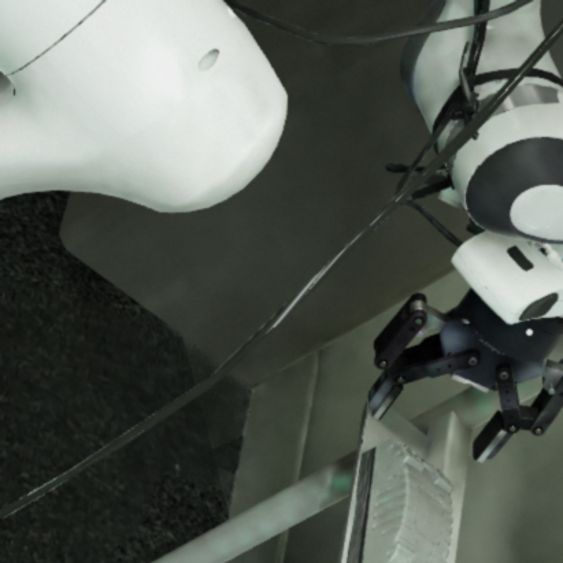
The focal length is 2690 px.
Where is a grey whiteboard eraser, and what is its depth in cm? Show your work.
Location: (402, 491)
Endpoints: (352, 527), (450, 540)
Size in pixels = sqrt((450 - 352)^2 + (540 - 527)^2) = 99 px
Physical size ≈ 7.5 cm
Depth = focal length * physical size / size in pixels = 2690 * 7.5 / 99 = 203.8 cm
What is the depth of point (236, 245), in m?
2.922
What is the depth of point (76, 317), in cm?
292.1
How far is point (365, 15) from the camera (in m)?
2.701
